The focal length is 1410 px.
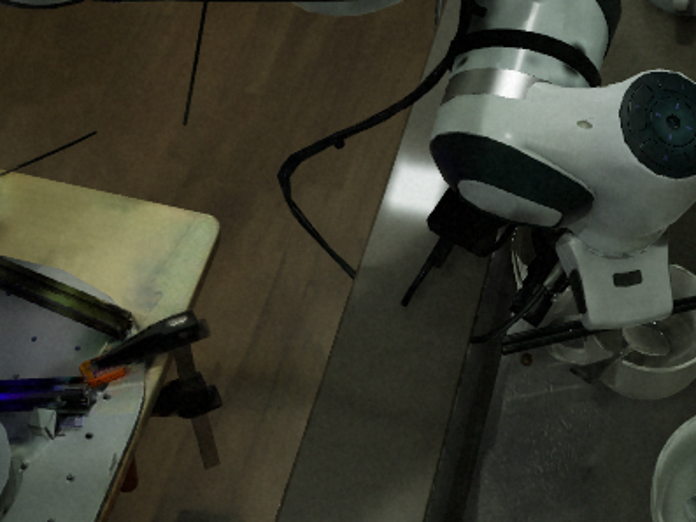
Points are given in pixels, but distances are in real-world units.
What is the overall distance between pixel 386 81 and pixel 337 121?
0.417 ft

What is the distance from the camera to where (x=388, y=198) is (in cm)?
108.7

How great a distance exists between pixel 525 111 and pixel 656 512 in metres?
0.361

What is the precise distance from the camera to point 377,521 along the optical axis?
3.018 ft

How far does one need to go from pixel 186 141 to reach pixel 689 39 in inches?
51.31

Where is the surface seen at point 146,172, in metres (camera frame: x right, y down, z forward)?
(-0.330, -0.145, 2.325)

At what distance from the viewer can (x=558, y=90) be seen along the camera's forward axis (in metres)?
0.871

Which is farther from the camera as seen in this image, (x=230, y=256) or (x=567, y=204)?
(x=230, y=256)

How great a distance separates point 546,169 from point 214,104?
159.6 cm

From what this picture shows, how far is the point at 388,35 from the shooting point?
2.514m

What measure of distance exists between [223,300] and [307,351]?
0.161 m

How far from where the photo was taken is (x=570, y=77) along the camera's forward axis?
891mm

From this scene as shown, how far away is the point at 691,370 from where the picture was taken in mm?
1130

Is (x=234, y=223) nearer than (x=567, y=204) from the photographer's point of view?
No

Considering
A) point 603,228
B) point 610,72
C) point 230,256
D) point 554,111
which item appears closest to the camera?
point 554,111

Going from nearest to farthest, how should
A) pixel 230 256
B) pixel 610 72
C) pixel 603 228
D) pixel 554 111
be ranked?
1. pixel 554 111
2. pixel 603 228
3. pixel 610 72
4. pixel 230 256

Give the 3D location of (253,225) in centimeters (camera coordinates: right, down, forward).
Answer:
(-15.1, -5.7, 225.4)

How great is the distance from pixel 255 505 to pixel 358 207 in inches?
21.72

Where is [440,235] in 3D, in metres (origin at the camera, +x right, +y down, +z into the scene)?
(0.068, -0.018, 1.021)

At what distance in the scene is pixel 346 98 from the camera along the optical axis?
2421 mm

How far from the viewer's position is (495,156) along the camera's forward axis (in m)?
0.874

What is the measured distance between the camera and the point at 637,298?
973mm

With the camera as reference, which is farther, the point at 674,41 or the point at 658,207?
the point at 674,41
